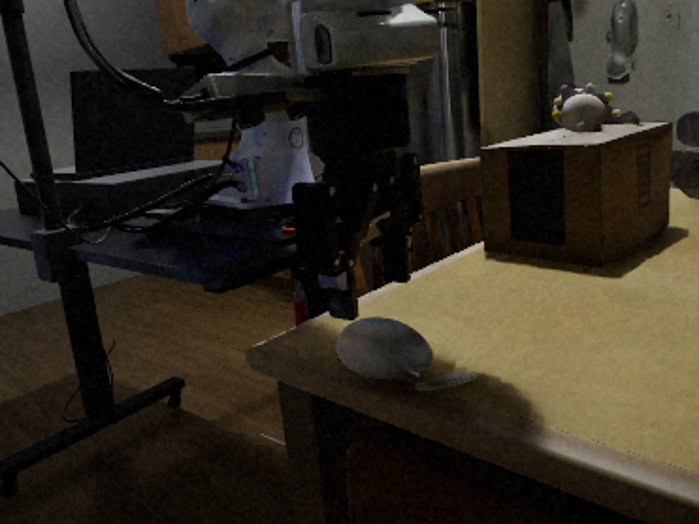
Input: Would you say the small brown cardboard box near (545, 210) sits under 300 millimetres away from the camera?
Output: no
Input: Give the depth of the spot at pixel (142, 114) relative to the camera. Answer in mm.
Output: Close to 1352 millimetres.
Input: how far away is the spot at pixel (488, 481) from the camera in this shot
Answer in mm.
Output: I'd estimate 429 millimetres.
Input: distance from camera to the spot at pixel (255, 36), in mm?
Output: The spot at pixel (255, 36) sits about 943 millimetres away.
Input: Say the depth of the spot at pixel (383, 308). Answer in mm.
Output: Roughly 617 millimetres.
Input: The spot at pixel (104, 204) vs the spot at pixel (679, 332): how much deeper into the scene is the first, in mm?
Output: About 691 millimetres.
Input: Quick one: depth of the spot at pixel (519, 310), in mm?
Output: The camera is 581 millimetres from the spot at pixel (519, 310).
Input: Not the pixel distance, the real one: how far is the spot at pixel (488, 481) from the small brown cardboard box near (545, 210), in mm?
Output: Around 385 millimetres, point to point.
